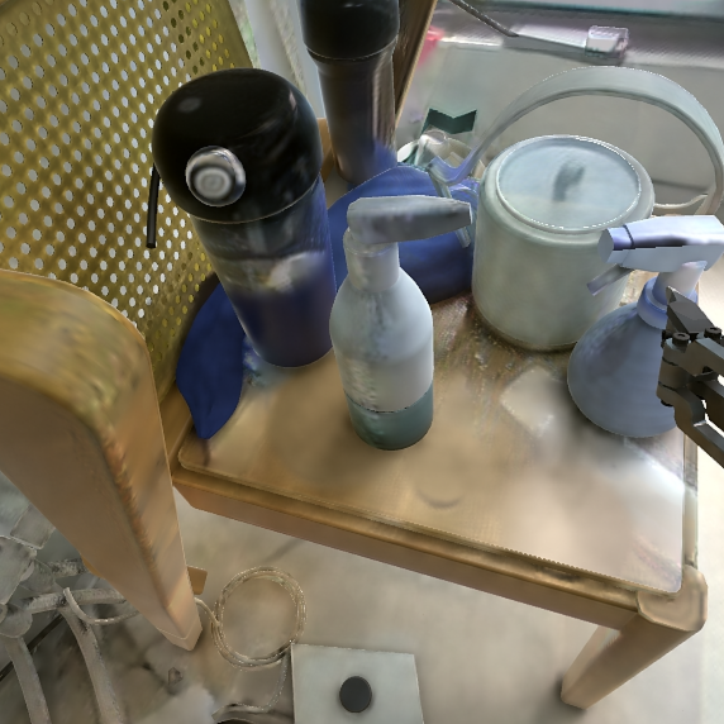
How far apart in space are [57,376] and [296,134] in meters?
0.24

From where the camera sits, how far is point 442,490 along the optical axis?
0.45 meters

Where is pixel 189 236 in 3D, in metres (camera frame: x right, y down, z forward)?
(-0.246, -0.180, 0.878)

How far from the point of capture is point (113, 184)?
439mm

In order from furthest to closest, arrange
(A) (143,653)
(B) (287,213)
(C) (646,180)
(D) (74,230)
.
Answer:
(A) (143,653) > (C) (646,180) > (D) (74,230) > (B) (287,213)

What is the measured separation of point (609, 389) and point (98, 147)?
1.277ft

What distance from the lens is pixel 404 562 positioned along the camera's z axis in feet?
1.56

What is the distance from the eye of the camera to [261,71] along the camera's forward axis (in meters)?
0.37

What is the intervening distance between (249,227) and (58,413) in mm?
241

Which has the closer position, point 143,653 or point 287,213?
point 287,213

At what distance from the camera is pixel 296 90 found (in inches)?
14.13

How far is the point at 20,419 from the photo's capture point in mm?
161

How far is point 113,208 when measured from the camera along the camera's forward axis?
0.44 meters

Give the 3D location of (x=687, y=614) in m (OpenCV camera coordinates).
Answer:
(0.207, 0.160, 0.394)

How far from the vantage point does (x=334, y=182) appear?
65.4 centimetres

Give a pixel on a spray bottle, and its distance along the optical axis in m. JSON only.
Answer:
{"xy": [396, 344], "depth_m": 0.367}

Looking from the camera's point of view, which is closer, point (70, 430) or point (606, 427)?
point (70, 430)

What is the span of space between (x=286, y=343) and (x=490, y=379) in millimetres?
166

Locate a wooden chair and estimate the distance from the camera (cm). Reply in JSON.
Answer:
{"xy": [81, 452], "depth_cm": 17.0}

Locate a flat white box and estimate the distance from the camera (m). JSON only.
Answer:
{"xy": [338, 715], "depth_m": 0.689}

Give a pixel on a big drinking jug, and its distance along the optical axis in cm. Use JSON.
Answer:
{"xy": [265, 189], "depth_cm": 34.5}
